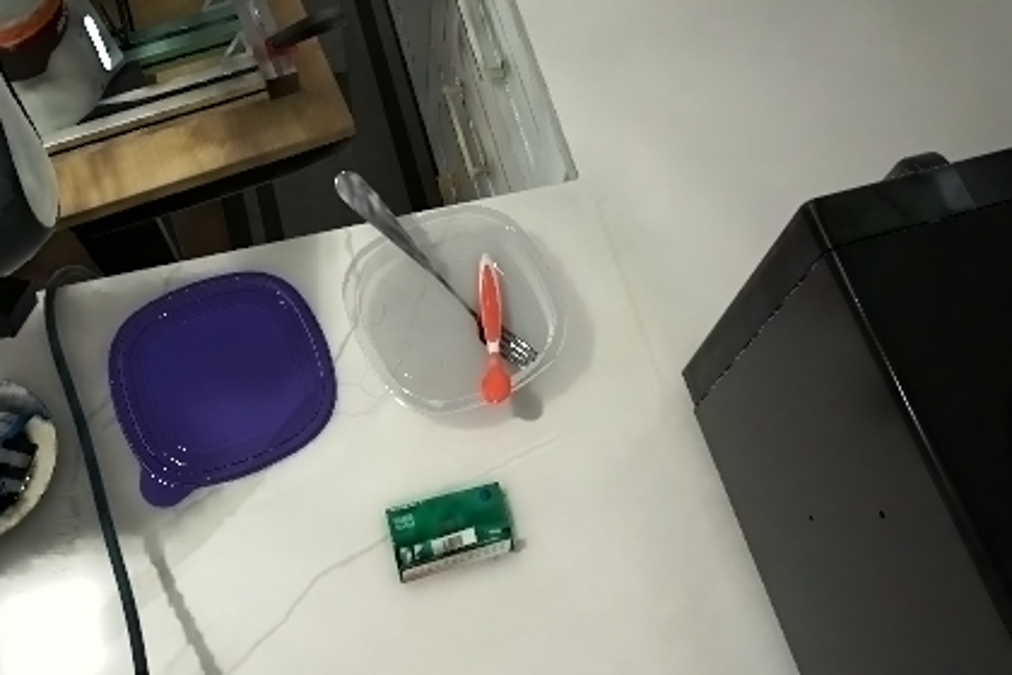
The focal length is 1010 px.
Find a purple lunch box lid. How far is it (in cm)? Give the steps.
Position in the image: (213, 379)
Edges: (118, 419), (324, 337)
Apparent span = sqrt((324 - 118)**2 + (419 - 337)**2) = 222 px
Physical span ~ 17.4 cm
Depth = focal length * physical span / apparent span = 1010 * 17.4 / 222 = 79.2 cm
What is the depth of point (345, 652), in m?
0.759
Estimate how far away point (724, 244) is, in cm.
94.1
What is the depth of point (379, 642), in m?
0.764
